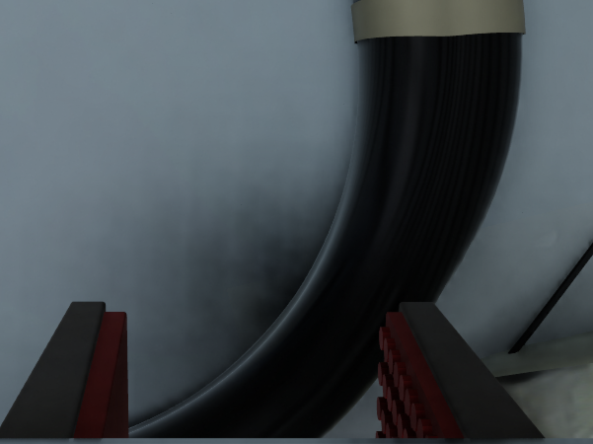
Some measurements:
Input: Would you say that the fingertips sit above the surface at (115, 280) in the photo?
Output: no
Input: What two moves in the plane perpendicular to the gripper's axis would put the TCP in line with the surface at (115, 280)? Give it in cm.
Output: left 3.5 cm and down 5.2 cm
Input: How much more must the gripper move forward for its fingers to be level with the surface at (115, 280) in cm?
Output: 19.2 cm
